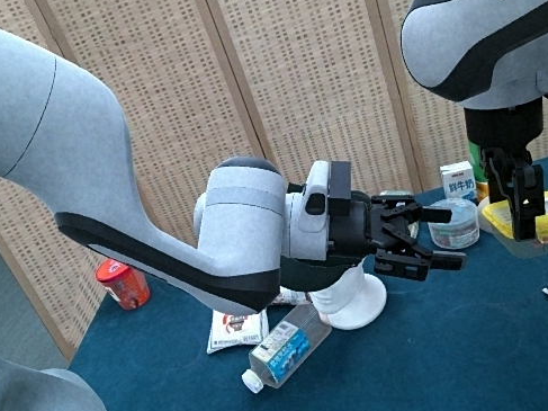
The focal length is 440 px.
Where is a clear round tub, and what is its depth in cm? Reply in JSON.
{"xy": [440, 234], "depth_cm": 94.3}
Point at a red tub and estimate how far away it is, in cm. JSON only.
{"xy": [138, 292], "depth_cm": 116.6}
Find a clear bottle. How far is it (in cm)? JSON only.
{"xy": [287, 340], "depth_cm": 79.8}
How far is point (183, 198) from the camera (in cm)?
147.4
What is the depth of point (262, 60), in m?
1.28
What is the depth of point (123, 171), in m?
0.37
